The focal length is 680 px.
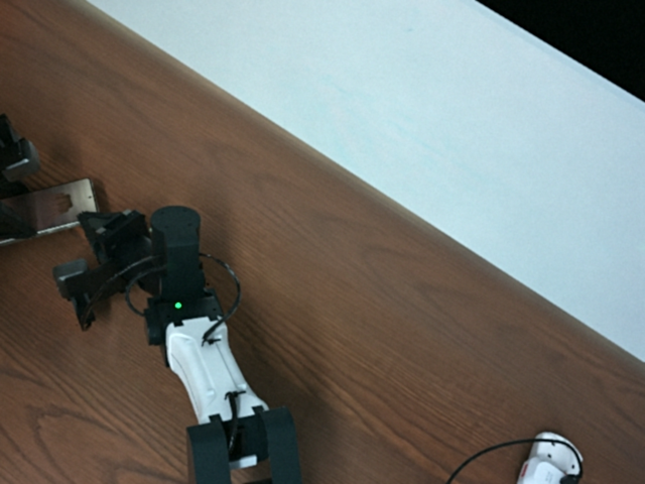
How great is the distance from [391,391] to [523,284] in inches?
12.33

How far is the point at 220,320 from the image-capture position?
2.427 ft

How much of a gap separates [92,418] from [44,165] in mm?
383

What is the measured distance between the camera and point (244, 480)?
0.84m

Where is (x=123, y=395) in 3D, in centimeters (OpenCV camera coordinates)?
(-24.9, 19.2, 85.3)

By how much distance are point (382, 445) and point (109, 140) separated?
0.60 m

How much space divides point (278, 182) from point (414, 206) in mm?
226

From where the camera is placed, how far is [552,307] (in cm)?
110.3

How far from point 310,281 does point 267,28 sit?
38.2 cm

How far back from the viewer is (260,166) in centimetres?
109.3

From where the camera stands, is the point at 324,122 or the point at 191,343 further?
the point at 324,122

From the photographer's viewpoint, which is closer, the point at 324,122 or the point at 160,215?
the point at 160,215

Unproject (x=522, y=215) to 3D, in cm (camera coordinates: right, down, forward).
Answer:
(29.8, -4.0, 101.5)

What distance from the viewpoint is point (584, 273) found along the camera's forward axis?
3.387 feet

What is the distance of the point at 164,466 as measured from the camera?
823 millimetres

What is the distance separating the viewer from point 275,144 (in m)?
1.12

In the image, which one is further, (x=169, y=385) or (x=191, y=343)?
(x=169, y=385)

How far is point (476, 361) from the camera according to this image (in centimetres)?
101.3

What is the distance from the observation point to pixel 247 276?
98.5 centimetres

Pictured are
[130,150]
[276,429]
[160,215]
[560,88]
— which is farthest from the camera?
[130,150]

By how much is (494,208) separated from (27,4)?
83.4cm

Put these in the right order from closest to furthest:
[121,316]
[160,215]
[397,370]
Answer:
1. [160,215]
2. [121,316]
3. [397,370]

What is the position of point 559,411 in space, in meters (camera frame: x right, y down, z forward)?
(0.350, 0.251, 1.007)
